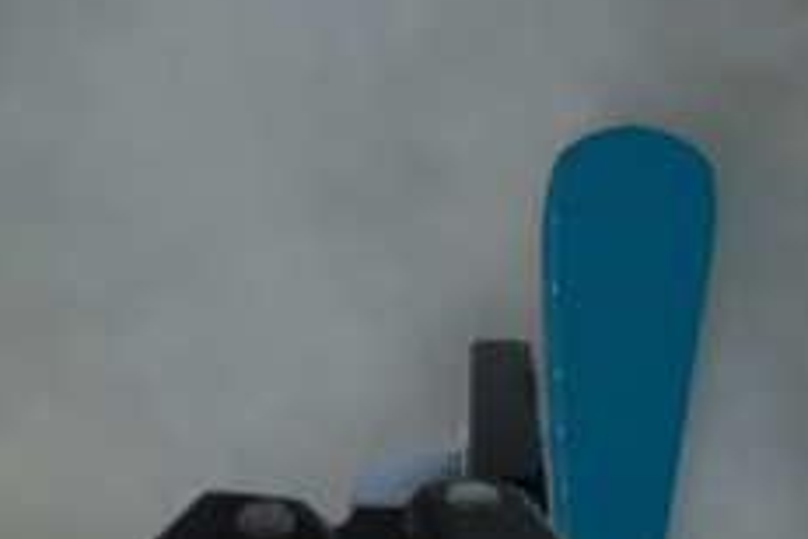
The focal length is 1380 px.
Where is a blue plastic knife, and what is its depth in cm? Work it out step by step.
Pixel: (617, 379)
Endpoints: (546, 354), (691, 375)
Size in the image = √((691 - 546)² + (375 - 354)²) = 147 px
True size ≈ 2.0 cm
Distance from the camera = focal length × true size / size in the image = 1380 × 2.0 / 147 = 18.8 cm
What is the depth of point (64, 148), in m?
0.19
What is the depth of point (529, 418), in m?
0.15
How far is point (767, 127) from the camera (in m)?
0.19
